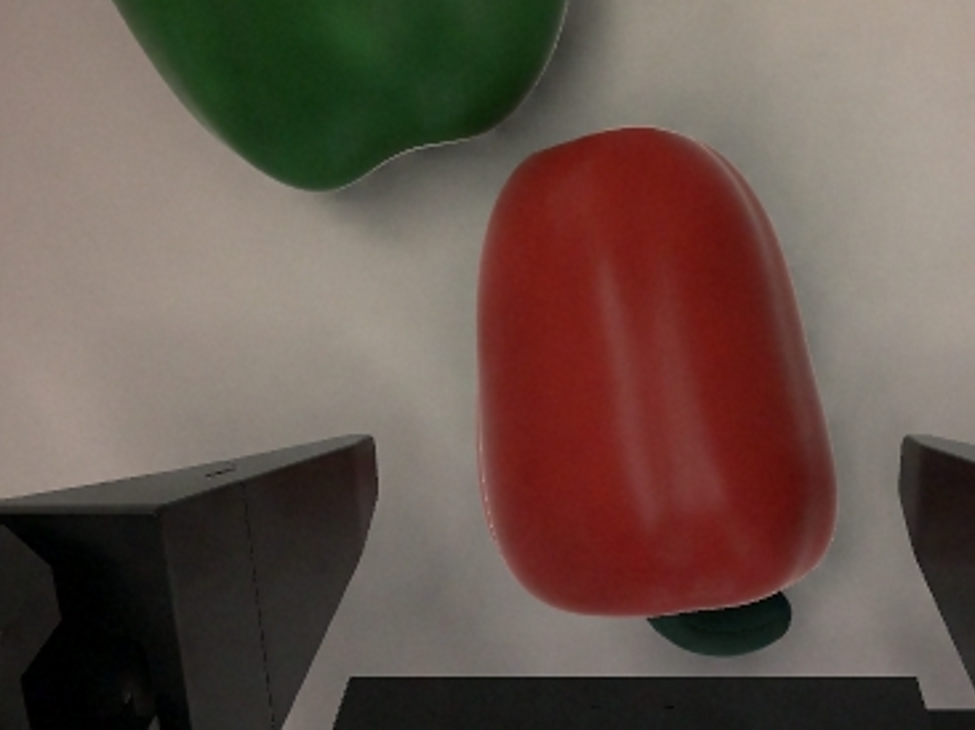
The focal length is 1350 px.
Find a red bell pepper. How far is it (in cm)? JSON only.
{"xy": [622, 329], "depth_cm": 19.5}
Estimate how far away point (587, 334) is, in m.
0.196
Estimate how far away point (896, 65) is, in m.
0.240
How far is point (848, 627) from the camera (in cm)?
25.9
